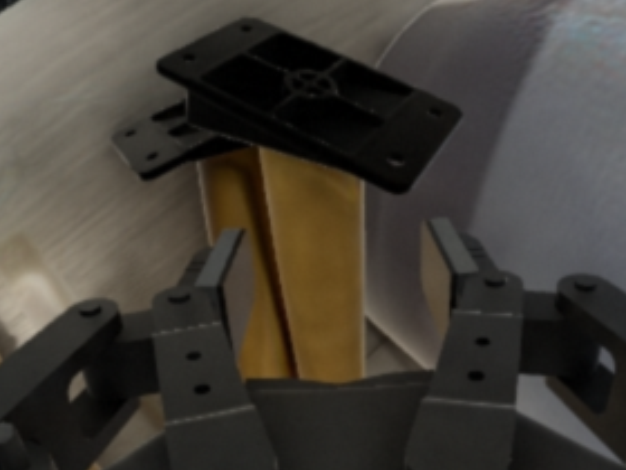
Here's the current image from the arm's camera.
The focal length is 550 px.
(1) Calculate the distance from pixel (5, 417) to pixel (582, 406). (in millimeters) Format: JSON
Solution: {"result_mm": 104}
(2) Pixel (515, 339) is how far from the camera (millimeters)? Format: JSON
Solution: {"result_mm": 82}
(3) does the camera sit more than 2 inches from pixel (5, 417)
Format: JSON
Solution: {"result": true}
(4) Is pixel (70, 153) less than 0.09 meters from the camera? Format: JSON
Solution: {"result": false}
